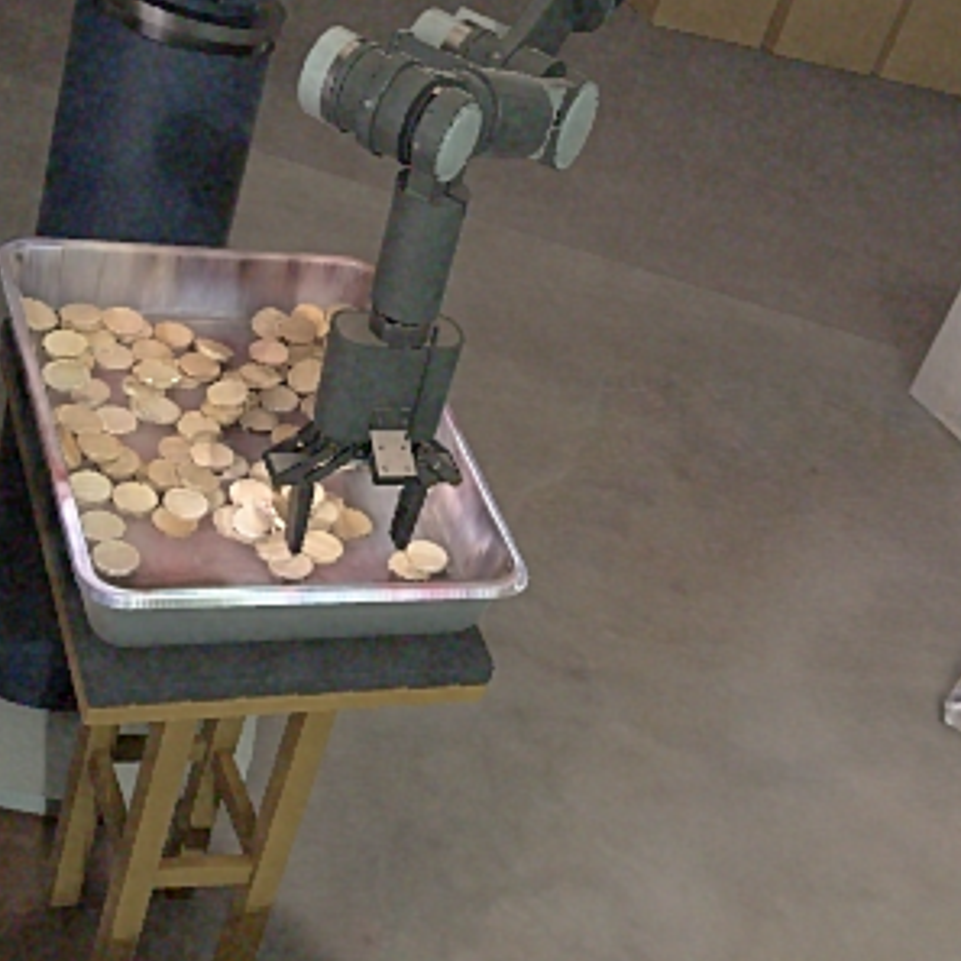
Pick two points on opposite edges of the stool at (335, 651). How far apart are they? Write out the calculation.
Real size ≈ 31.5 cm
Edge pixels: (71, 674), (481, 639)
Apparent size = √((481 − 71)² + (674 − 639)²) = 411 px
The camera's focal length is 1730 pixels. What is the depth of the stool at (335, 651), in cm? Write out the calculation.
Depth = focal length × real size / apparent size = 1730 × 31.5 / 411 = 132.6 cm
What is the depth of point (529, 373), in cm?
310.7
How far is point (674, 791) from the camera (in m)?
2.279
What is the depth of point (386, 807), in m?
2.050
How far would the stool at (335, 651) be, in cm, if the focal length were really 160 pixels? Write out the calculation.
Depth = focal length × real size / apparent size = 160 × 31.5 / 411 = 12.3 cm
